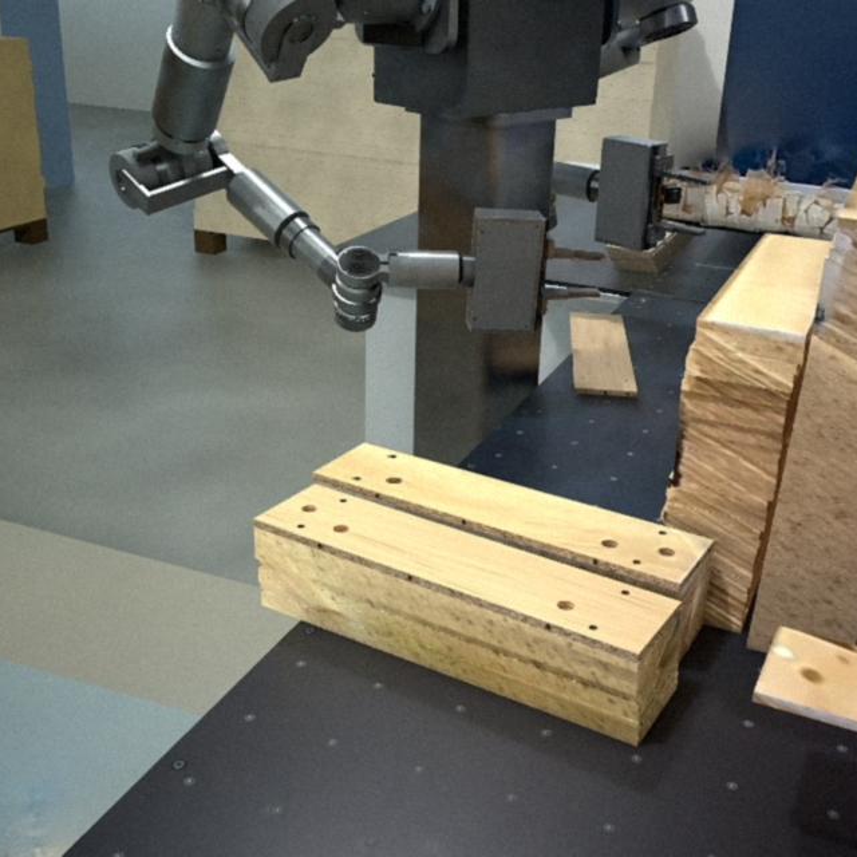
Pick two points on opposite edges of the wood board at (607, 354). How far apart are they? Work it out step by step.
Physical span ≈ 9.6 cm
Endpoints: (571, 356), (629, 353)
Span in pixels = √((629 - 571)² + (356 - 353)²) = 58 px
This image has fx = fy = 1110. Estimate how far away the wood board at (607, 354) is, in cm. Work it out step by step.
Distance = focal length · physical span / span in pixels = 1110 · 9.6 / 58 = 183.7 cm
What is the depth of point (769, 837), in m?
0.80
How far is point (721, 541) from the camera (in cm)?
102.2
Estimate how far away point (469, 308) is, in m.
1.42
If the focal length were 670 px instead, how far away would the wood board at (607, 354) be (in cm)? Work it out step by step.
Distance = focal length · physical span / span in pixels = 670 · 9.6 / 58 = 110.9 cm
